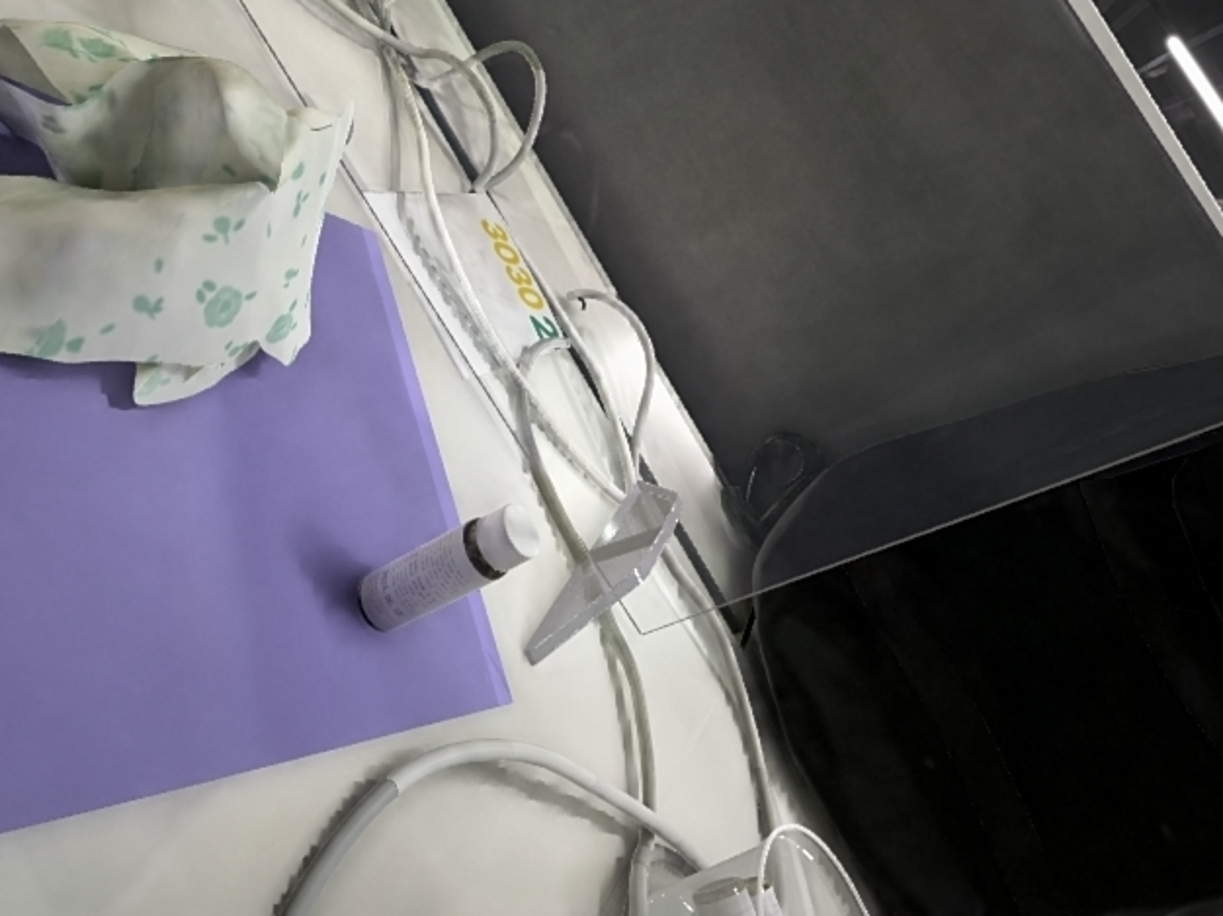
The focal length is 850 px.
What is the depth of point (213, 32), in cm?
45.6
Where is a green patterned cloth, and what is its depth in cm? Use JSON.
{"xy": [206, 284], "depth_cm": 27.6}
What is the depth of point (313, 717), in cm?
28.9
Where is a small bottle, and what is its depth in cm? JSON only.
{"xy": [378, 596], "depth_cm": 32.5}
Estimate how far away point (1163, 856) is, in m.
0.53
